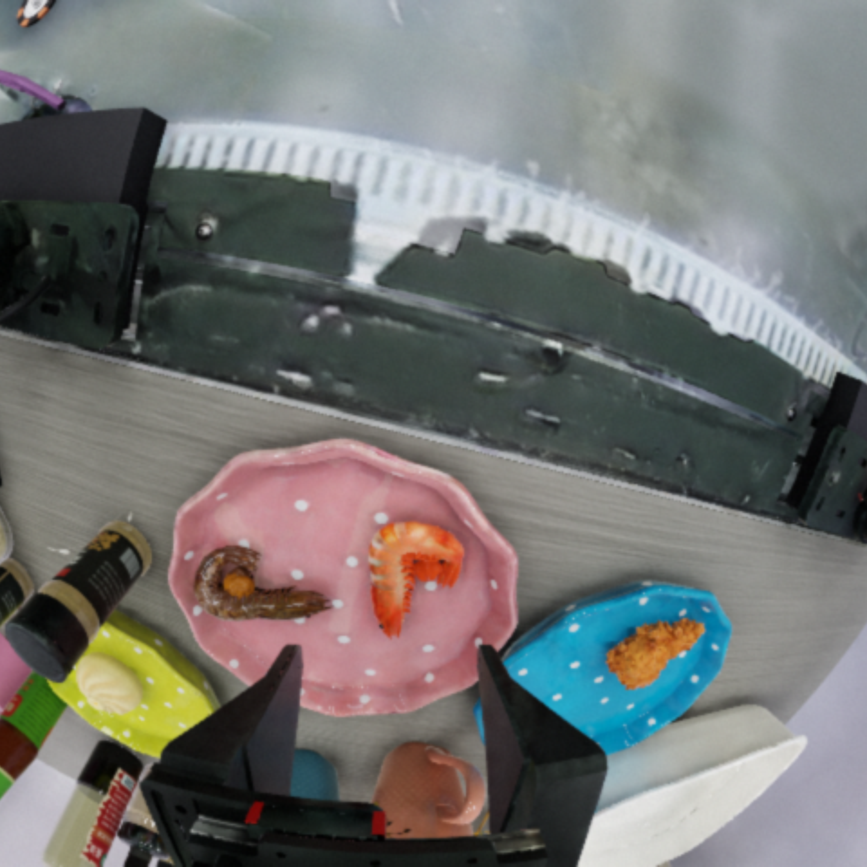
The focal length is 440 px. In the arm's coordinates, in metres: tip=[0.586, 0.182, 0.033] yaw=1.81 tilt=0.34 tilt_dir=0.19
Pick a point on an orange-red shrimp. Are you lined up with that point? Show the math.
Orange-red shrimp: at (389, 596)
Going straight down, the gripper lands at: (393, 586)
Error right in the picture ~ -0.002 m
Error up in the picture ~ -0.008 m
Picture right, in the arm's axes = (cos(yaw), sin(yaw)) = (cos(1.81), sin(1.81)) = (-0.237, 0.972)
Picture up, in the arm's axes = (-sin(yaw), cos(yaw)) = (-0.972, -0.237)
Move = error right * picture right + error up * picture up = -0.002 * (-0.237, 0.972) + (-0.008) * (-0.972, -0.237) = (0.008, 0.000) m
Target = tip + move = (0.586, 0.182) + (0.008, 0.000) = (0.594, 0.182) m
Distance to move = sqrt(0.008**2 + 0.000**2) = 0.008 m
Lined up (within 0.02 m)? 0.008 < 0.02, so yes
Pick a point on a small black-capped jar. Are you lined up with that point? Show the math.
Small black-capped jar: at (116, 566)
Going straight down, the gripper lands at: (393, 586)
Error right in the picture ~ -0.156 m
Error up in the picture ~ 0.006 m
Picture right, in the arm's axes = (cos(yaw), sin(yaw)) = (cos(1.81), sin(1.81)) = (-0.237, 0.972)
Picture up, in the arm's axes = (-sin(yaw), cos(yaw)) = (-0.972, -0.237)
Move = error right * picture right + error up * picture up = -0.156 * (-0.237, 0.972) + 0.006 * (-0.972, -0.237) = (0.031, -0.153) m
Target = tip + move = (0.586, 0.182) + (0.031, -0.153) = (0.617, 0.029) m
Distance to move = sqrt(0.031**2 + (-0.153)**2) = 0.156 m
Lined up (within 0.02 m)? 0.156 >= 0.02, so no
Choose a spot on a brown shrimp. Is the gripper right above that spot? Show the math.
Brown shrimp: at (226, 605)
Going straight down, the gripper lands at: (393, 586)
Error right in the picture ~ -0.093 m
Error up in the picture ~ -0.019 m
Picture right, in the arm's axes = (cos(yaw), sin(yaw)) = (cos(1.81), sin(1.81)) = (-0.237, 0.972)
Picture up, in the arm's axes = (-sin(yaw), cos(yaw)) = (-0.972, -0.237)
Move = error right * picture right + error up * picture up = -0.093 * (-0.237, 0.972) + (-0.019) * (-0.972, -0.237) = (0.041, -0.086) m
Target = tip + move = (0.586, 0.182) + (0.041, -0.086) = (0.627, 0.096) m
Distance to move = sqrt(0.041**2 + (-0.086)**2) = 0.095 m
Lined up (within 0.02 m)? 0.095 >= 0.02, so no
